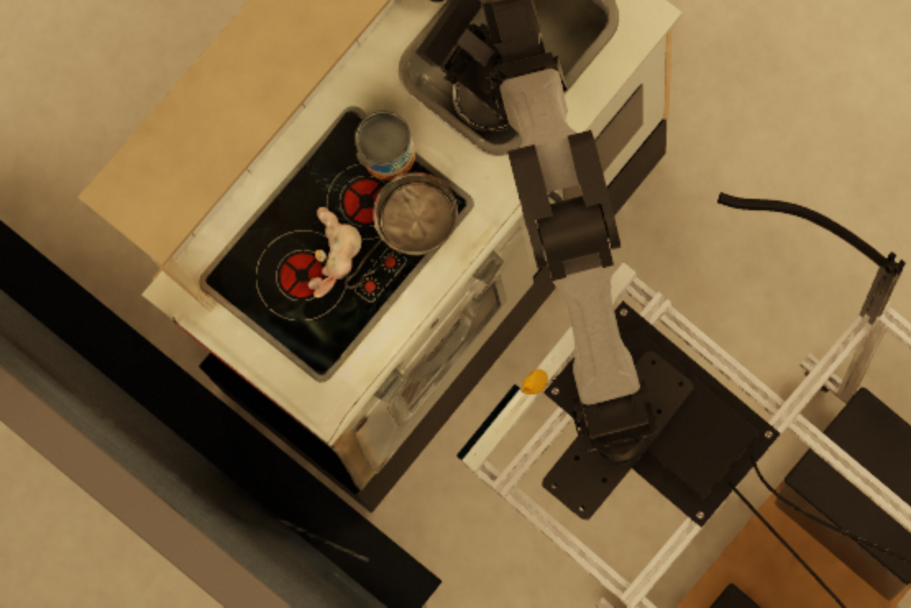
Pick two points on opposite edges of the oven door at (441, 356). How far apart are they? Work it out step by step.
True size: about 32.4 cm
Opposite edges: (362, 454), (527, 253)
Apparent size = sqrt((527 - 362)^2 + (454 - 253)^2) = 260 px
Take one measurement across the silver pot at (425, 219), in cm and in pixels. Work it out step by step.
True size: about 7.9 cm
Opposite edges: (377, 194), (405, 254)
Apparent size = sqrt((405 - 377)^2 + (254 - 194)^2) = 66 px
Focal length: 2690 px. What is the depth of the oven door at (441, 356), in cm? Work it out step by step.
Depth = focal length * true size / apparent size = 2690 * 32.4 / 260 = 335.2 cm
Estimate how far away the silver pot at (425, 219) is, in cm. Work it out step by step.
Depth = focal length * true size / apparent size = 2690 * 7.9 / 66 = 322.0 cm
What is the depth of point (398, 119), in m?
3.09
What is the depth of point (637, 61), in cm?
318.9
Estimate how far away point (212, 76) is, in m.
2.74
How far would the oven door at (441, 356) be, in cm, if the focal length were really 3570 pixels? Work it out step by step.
Depth = focal length * true size / apparent size = 3570 * 32.4 / 260 = 444.9 cm
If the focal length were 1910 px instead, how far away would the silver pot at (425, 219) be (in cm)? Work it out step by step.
Depth = focal length * true size / apparent size = 1910 * 7.9 / 66 = 228.6 cm
